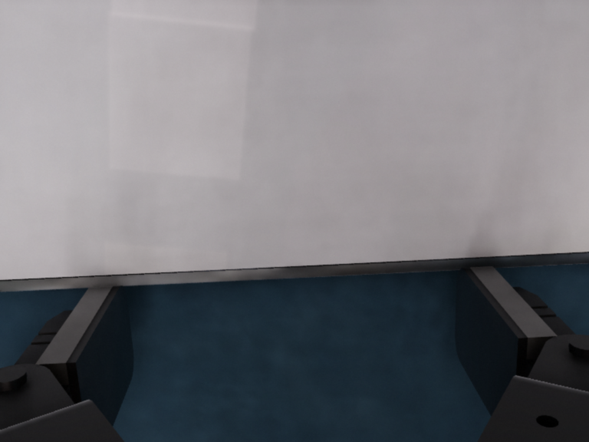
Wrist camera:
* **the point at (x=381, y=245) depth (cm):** 14.2
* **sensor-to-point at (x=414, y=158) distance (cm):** 13.3
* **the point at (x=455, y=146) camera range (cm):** 13.3
